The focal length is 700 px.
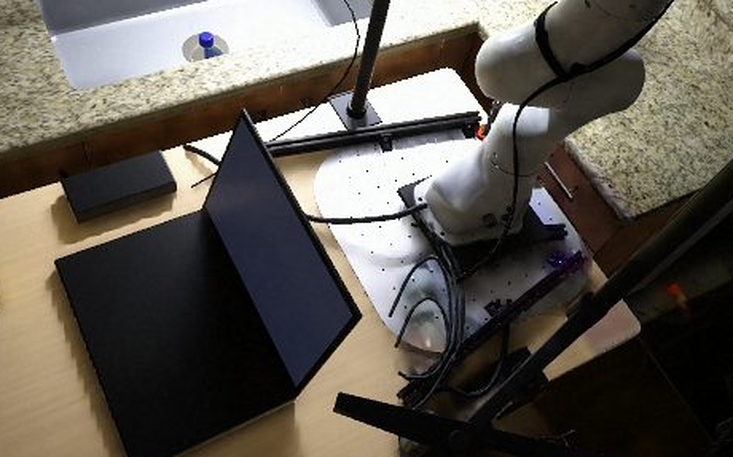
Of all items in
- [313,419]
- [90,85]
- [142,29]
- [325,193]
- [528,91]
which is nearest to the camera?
[528,91]

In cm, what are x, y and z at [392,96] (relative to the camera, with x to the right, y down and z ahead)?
(5.6, -28.0, 147.6)

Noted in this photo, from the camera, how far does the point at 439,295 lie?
48.85 inches

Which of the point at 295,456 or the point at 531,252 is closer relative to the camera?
the point at 295,456

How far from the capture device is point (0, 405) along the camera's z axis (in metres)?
1.029

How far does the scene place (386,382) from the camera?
1147 mm

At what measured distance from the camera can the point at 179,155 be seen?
1.309m

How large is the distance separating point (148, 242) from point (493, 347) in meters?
0.616

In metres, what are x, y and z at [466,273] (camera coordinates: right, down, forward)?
(0.173, 0.077, 1.212)

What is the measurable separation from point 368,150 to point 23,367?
0.718m

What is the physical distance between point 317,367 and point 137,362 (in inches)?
11.30

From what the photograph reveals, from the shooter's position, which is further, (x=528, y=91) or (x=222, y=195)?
(x=222, y=195)

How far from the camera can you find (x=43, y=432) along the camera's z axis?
102.0cm

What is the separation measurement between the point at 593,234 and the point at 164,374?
36.73 inches

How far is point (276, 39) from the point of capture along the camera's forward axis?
1718 millimetres

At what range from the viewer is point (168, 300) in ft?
3.719

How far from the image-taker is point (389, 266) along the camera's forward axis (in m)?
1.254
